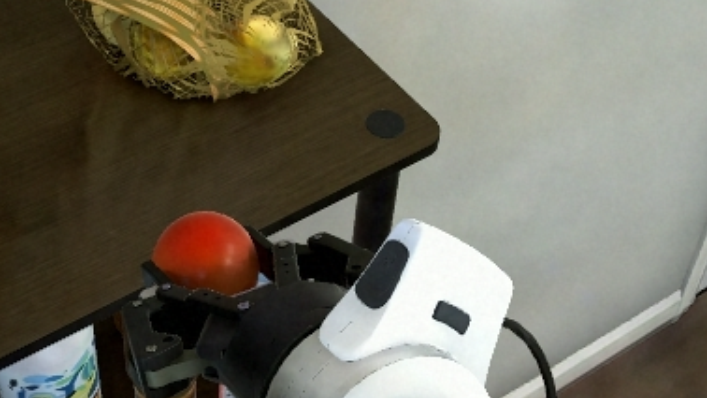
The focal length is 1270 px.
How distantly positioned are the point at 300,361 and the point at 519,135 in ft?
4.234

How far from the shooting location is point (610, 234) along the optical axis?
2.203 metres

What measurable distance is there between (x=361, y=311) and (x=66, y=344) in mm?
451

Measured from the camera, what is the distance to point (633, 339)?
2.575 metres

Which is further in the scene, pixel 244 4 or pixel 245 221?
pixel 244 4

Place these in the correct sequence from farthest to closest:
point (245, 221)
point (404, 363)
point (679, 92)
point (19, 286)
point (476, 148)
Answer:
point (679, 92), point (476, 148), point (245, 221), point (19, 286), point (404, 363)

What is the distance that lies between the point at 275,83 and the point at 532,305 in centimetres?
136.2

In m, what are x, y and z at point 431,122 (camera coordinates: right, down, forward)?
(0.055, -0.055, 0.903)

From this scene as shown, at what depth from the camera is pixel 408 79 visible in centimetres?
154.3

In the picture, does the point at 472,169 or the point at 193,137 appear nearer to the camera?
the point at 193,137

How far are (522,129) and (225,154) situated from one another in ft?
3.216

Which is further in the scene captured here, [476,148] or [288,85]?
[476,148]

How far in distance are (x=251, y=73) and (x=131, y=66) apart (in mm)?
96

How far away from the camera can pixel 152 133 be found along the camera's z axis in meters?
0.873

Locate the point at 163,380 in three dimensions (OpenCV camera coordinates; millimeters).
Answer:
(-91, 87, 610)

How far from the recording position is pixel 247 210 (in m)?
0.833

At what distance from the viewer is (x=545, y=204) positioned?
1977 mm

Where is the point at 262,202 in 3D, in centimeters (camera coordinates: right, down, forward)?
(-6.0, 0.2, 83.9)

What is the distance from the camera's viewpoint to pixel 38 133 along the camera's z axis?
2.836 ft

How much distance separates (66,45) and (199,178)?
0.163 m

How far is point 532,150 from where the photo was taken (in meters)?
1.842

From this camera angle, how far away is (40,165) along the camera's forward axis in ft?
2.772

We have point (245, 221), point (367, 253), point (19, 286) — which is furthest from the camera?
point (245, 221)
